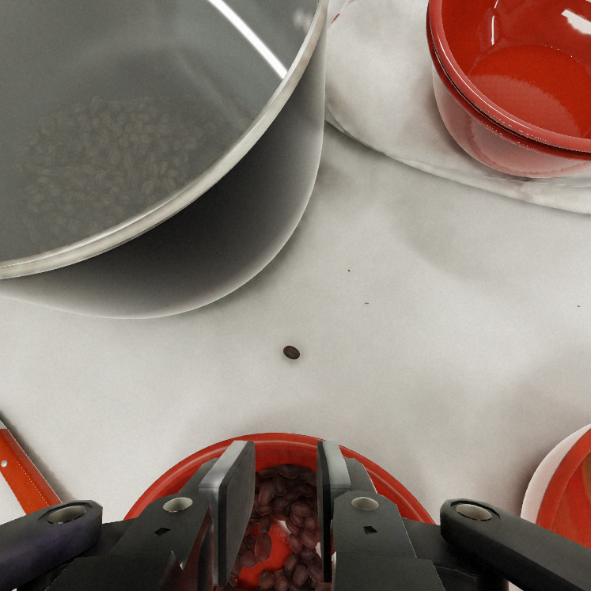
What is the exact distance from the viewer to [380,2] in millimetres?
252

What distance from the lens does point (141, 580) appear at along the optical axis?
0.031 m

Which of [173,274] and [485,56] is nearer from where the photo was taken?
[173,274]

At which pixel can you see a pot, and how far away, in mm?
[225,259], 154 mm

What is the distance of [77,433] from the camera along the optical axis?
19.3 centimetres

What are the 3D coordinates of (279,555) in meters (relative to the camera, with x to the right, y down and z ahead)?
(-0.009, 0.152, 0.157)

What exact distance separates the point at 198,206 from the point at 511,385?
0.199m

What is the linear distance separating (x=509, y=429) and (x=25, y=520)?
0.717 ft

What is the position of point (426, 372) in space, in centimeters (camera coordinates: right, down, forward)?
(8.2, 5.1, 18.5)

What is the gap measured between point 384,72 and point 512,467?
10.78 inches

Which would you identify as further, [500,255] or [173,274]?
[500,255]

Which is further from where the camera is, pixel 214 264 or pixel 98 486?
pixel 98 486

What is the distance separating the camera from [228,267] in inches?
6.36

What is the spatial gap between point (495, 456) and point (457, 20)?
0.270 m

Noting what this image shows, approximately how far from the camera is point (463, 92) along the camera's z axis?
0.166 m

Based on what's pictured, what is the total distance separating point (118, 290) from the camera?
0.135 metres

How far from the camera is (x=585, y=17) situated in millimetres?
221

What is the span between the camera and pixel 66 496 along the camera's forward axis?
7.17 inches
